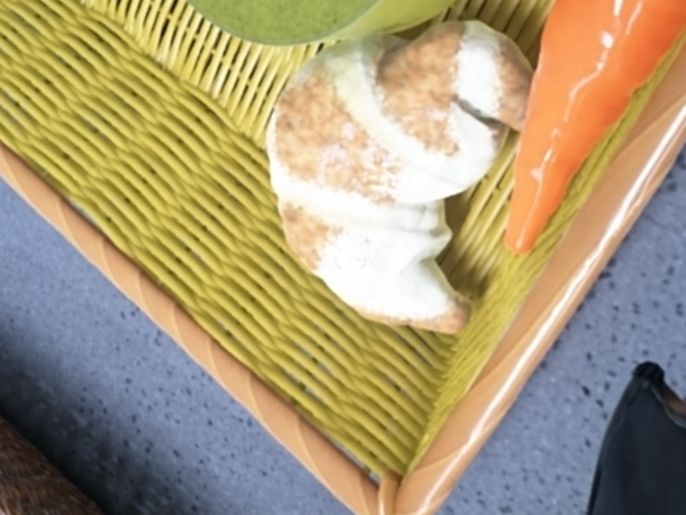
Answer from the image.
Question: I want to know how far the spot at x=72, y=265 is from the spot at x=294, y=356.
Options: 40 in | 7 in | 12 in | 22 in
Answer: 7 in

Question: depth of the spot at x=72, y=265
Options: 18 in | 125 in | 66 in | 35 in
Answer: 18 in

Question: Looking at this photo, what's the depth of the spot at x=91, y=203?
Options: 15 in | 7 in
Answer: 15 in

Question: Estimate the camera's range to the spot at x=206, y=268.
Options: 14 in | 57 in | 22 in | 36 in
Answer: 14 in

Question: Guess how far the spot at x=144, y=119 is from the lens.
Options: 15 in | 24 in
Answer: 15 in

Question: What's the z-distance of the spot at x=273, y=61 from the camera?
Options: 64 in | 30 in | 14 in | 137 in
Answer: 14 in

